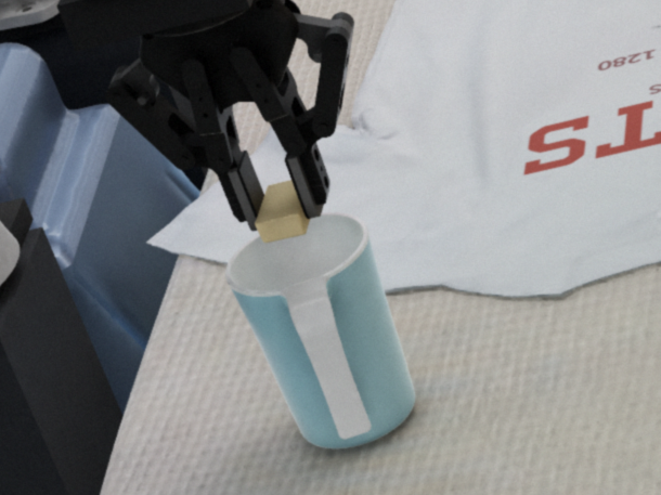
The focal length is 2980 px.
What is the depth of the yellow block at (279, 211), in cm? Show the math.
Actual size ≈ 2.4 cm
Opposite edges: (256, 217), (301, 206)
Size in pixels = √((301 - 256)² + (217 - 206)²) = 46 px
Depth = focal length × actual size / size in pixels = 2980 × 2.4 / 46 = 155.5 cm
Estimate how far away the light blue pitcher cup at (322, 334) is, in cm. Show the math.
Actual size ≈ 7.0 cm
Opposite edges: (264, 355), (390, 312)
Size in pixels = √((390 - 264)² + (355 - 312)²) = 133 px
Depth = focal length × actual size / size in pixels = 2980 × 7.0 / 133 = 156.8 cm
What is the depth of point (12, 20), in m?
2.28
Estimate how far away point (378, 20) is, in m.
2.08
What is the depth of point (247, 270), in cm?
158.6
